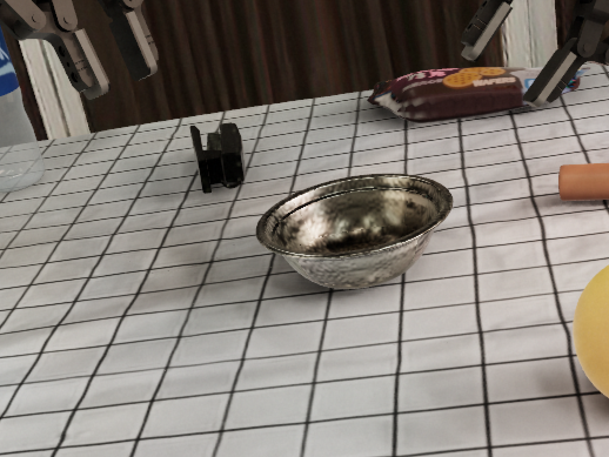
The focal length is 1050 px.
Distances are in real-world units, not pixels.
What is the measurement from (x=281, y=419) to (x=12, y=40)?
2.472 ft

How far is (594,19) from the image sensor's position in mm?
642

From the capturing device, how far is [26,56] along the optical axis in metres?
1.179

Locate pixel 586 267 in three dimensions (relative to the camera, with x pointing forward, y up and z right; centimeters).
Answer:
(66.4, -2.5, 17.8)

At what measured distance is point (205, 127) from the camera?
108.9cm

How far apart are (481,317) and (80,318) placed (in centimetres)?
28.2

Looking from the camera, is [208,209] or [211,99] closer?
[208,209]

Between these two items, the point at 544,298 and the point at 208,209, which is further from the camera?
the point at 208,209

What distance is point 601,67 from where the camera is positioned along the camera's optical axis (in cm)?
102.7

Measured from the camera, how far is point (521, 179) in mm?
812

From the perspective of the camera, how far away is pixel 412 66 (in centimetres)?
116.0

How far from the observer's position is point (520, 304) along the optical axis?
0.635 metres

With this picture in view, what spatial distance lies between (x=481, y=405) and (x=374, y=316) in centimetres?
12.6

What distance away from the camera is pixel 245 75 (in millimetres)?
1179

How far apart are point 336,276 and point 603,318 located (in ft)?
0.716

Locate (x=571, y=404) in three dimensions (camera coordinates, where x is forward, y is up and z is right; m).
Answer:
(0.532, -0.090, 0.137)

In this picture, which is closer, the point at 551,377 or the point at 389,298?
the point at 551,377
